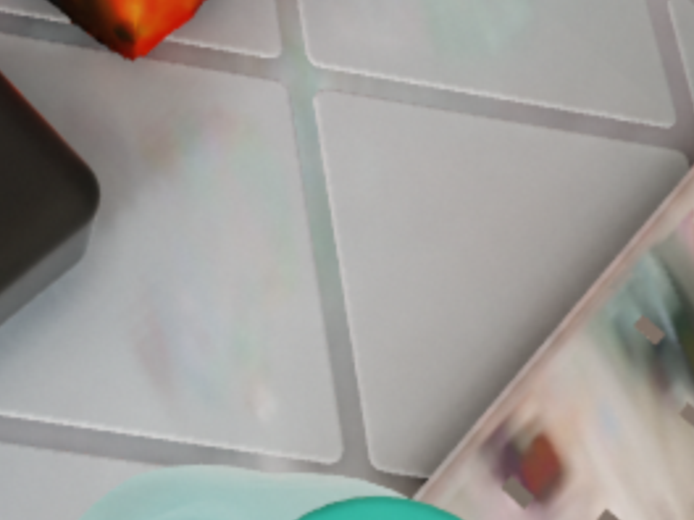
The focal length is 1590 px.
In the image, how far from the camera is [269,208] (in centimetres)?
41.4

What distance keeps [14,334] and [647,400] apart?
0.502 ft

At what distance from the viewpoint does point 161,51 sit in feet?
1.388

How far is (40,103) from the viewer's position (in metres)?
0.408

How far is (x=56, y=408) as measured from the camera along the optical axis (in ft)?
1.253

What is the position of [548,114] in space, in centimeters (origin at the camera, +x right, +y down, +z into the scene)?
(5.6, -4.1, 44.5)

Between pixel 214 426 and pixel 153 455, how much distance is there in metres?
0.016

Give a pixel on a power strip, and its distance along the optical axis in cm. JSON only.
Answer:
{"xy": [621, 371], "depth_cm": 39.0}

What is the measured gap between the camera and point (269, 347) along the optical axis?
400 mm

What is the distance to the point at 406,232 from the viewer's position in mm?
421

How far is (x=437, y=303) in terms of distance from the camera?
41.6 centimetres

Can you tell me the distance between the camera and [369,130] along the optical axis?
42.9cm

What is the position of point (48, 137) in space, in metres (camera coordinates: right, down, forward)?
(-0.068, -0.028, 0.359)
